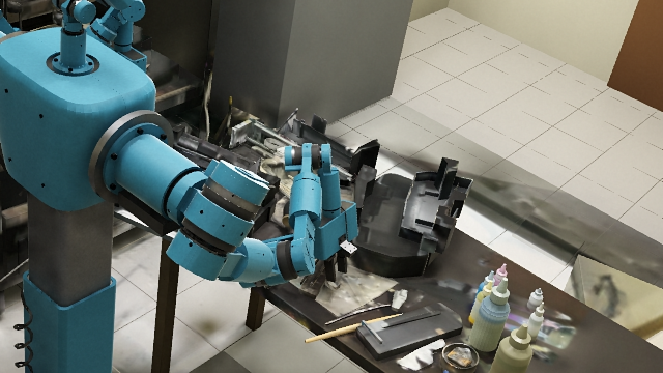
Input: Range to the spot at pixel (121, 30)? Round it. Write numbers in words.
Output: Seven feet.
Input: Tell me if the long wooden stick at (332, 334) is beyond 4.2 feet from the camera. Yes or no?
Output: Yes.
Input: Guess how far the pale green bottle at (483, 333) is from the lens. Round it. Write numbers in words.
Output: Seven feet.
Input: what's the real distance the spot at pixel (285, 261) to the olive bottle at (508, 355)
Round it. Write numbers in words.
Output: Two feet.
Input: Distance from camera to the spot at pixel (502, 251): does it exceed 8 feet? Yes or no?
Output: Yes.
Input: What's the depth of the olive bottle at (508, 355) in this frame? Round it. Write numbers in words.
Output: Seven feet.
